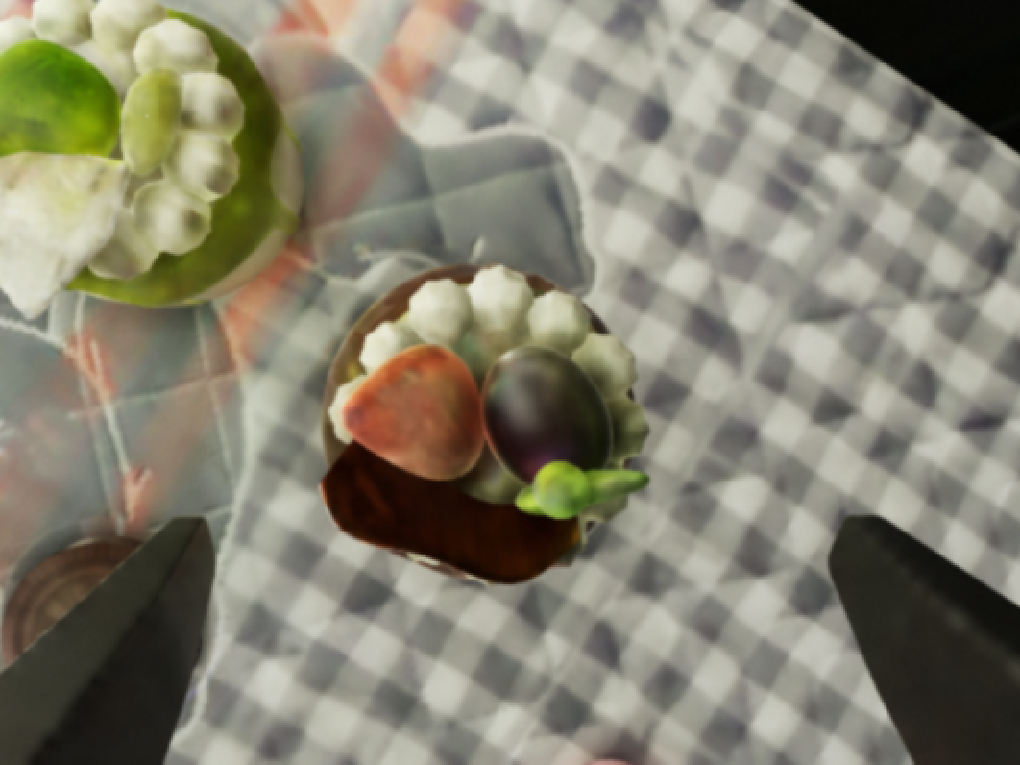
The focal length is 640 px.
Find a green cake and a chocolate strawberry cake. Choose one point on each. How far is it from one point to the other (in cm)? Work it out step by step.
Green cake: at (52, 164), depth ≈ 11.7 cm
Chocolate strawberry cake: at (427, 441), depth ≈ 10.3 cm
Gap across the image ≈ 8.4 cm
Depth gap = 11.7 − 10.3 = 1.4 cm
Total distance = √(gap across the image² + depth gap²) = √(8.4² + 1.4²) = 8.5 cm
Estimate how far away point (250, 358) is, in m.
0.17
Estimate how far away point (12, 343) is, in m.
0.17
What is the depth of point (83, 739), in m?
0.06
